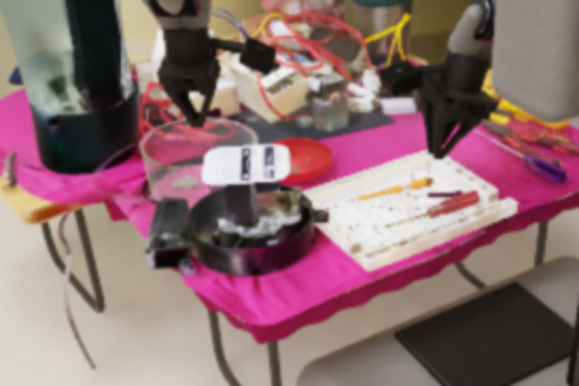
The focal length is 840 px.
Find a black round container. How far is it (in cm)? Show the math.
Location: (236, 219)
Endpoints: (155, 209), (313, 209)
Size in pixels = 313 - 155 = 158 px
Physical size ≈ 20.3 cm
Distance from the camera = focal length · physical size / size in pixels = 840 · 20.3 / 158 = 107.9 cm
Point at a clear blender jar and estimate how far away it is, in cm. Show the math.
Location: (66, 45)
Endpoints: (15, 56), (124, 38)
Size in pixels = √((124 - 15)² + (56 - 38)²) = 110 px
Physical size ≈ 15.5 cm
Distance from the camera = focal length · physical size / size in pixels = 840 · 15.5 / 110 = 118.4 cm
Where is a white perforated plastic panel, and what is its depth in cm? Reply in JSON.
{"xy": [389, 177], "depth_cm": 117.4}
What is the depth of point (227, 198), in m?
0.995
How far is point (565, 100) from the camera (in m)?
0.705
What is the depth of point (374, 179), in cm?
116.0
